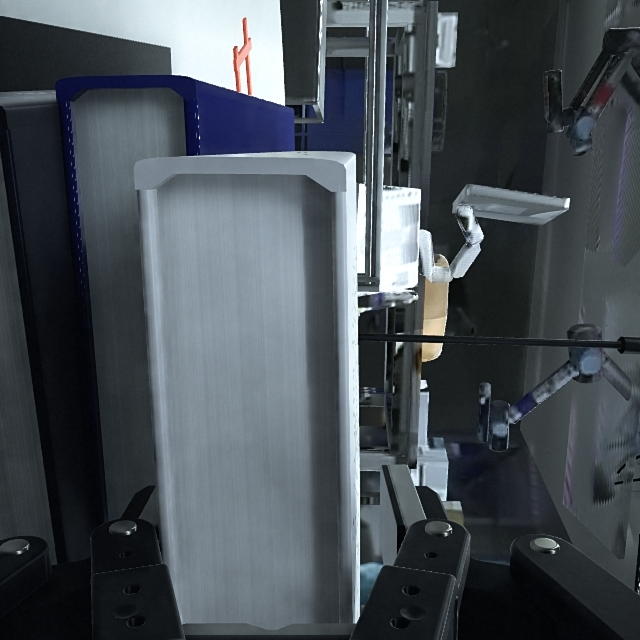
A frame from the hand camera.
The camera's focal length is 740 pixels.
<question>The surface at column 192, row 564 to the surface at column 75, row 28, how far? Report lengths in millimetres. Return JSON.</question>
<answer>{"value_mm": 247}</answer>
<question>Check whether the white book at column 291, row 428 lies at a greater depth than the surface at column 51, row 101. Return JSON.</question>
<answer>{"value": false}</answer>
<question>Is it the surface at column 192, row 564 or the surface at column 561, row 587 that's farther from the camera? Return JSON.</question>
<answer>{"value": "surface at column 192, row 564"}</answer>
